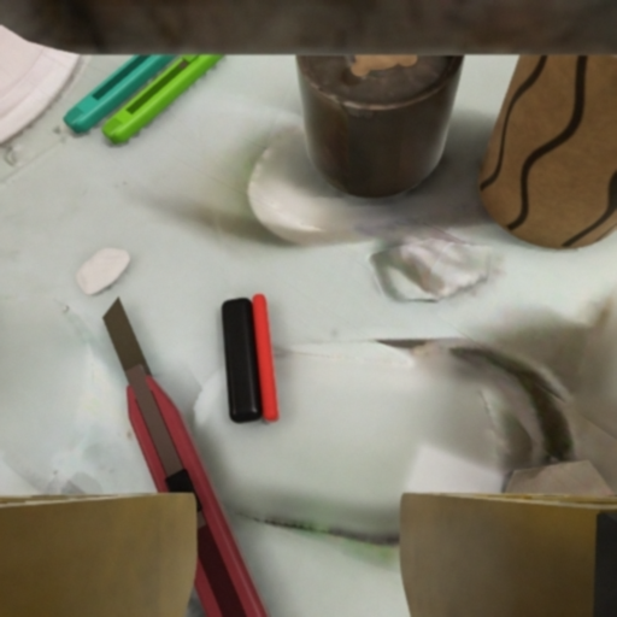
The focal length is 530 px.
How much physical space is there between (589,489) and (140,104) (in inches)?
10.47

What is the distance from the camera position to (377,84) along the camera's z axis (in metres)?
0.20

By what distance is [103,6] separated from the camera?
0.054ft

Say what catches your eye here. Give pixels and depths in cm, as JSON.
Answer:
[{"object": "red utility knife", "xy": [177, 463], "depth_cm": 20.2}, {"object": "crumpled clear scrap", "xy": [427, 262], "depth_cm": 22.8}, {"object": "teal utility knife", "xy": [118, 80], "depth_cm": 28.2}, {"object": "lime green utility knife", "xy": [164, 97], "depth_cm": 27.7}]

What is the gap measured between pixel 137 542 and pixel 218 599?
140 millimetres

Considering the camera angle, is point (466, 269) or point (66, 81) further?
point (66, 81)

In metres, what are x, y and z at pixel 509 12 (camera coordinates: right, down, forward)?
(0.006, -0.009, 0.017)

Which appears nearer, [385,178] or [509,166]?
[509,166]

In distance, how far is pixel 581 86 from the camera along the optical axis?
0.523 feet

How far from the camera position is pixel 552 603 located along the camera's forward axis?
1.57 inches

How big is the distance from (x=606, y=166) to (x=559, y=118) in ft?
0.08

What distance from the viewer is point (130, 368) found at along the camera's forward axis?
224mm

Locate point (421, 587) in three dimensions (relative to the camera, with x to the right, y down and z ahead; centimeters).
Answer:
(1.7, 4.1, 7.8)

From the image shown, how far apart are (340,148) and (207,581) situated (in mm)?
173

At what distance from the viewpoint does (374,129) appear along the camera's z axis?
8.08 inches

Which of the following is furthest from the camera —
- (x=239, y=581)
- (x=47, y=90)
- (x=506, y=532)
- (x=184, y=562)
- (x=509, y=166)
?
(x=47, y=90)

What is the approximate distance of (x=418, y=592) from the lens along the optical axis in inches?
3.14

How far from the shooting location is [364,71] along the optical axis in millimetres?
206
